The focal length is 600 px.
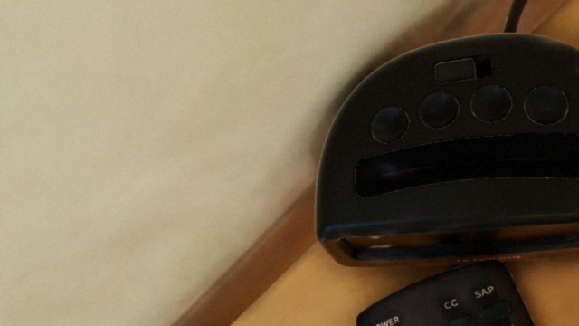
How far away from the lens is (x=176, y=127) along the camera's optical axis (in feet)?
0.482

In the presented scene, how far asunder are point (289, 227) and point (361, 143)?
0.324 ft

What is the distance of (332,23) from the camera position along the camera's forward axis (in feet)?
0.531

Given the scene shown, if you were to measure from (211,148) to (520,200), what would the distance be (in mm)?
84

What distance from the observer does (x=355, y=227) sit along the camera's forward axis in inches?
6.90

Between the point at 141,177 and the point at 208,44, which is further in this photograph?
the point at 141,177

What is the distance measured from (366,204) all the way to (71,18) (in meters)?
0.101

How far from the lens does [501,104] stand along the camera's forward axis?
169 mm

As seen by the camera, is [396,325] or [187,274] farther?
[187,274]

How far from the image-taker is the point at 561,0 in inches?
12.01

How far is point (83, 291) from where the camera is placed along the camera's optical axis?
177mm

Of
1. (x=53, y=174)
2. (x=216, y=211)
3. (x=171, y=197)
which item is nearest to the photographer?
(x=53, y=174)

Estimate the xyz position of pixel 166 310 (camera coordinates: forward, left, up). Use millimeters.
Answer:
(238, 49, -58)

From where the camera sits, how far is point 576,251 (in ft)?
0.593

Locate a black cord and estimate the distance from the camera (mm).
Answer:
[511, 15], 194 mm

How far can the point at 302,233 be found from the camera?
0.955 feet

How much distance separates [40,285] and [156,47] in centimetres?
7.7

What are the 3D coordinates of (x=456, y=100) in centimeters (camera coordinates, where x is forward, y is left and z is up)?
(17.3, -4.8, 1.8)
